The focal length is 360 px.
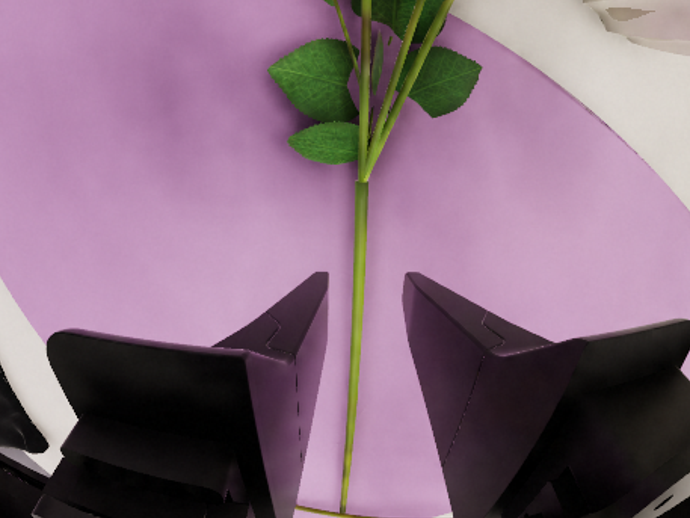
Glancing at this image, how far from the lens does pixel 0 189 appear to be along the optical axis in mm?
133

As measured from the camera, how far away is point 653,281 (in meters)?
0.172

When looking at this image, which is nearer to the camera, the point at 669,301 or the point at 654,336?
the point at 654,336

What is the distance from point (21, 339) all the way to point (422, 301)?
0.278 meters

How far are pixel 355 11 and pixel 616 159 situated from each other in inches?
5.57

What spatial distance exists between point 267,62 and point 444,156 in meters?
0.079

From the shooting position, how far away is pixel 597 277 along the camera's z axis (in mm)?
167

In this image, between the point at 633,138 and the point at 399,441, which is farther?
the point at 399,441

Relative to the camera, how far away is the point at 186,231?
0.148m

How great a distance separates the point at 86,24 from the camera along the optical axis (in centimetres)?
10.3

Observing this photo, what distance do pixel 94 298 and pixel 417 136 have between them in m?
0.185

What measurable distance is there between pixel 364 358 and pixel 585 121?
15.9cm

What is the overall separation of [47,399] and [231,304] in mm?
225

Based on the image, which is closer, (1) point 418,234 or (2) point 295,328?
(2) point 295,328

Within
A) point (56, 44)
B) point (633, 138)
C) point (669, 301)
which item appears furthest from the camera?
point (669, 301)

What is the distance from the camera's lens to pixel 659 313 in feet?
0.605

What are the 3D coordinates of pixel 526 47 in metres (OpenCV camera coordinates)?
(0.078, -0.086, 0.118)

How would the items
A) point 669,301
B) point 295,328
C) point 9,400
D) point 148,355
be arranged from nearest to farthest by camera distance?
point 148,355, point 295,328, point 669,301, point 9,400

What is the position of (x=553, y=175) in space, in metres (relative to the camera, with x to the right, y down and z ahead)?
(0.096, -0.035, 0.141)

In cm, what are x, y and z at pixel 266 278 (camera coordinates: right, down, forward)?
(-3.5, 0.9, 15.9)

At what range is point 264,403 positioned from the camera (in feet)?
0.134

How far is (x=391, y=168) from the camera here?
0.139m

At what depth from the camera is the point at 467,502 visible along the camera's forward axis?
0.060m
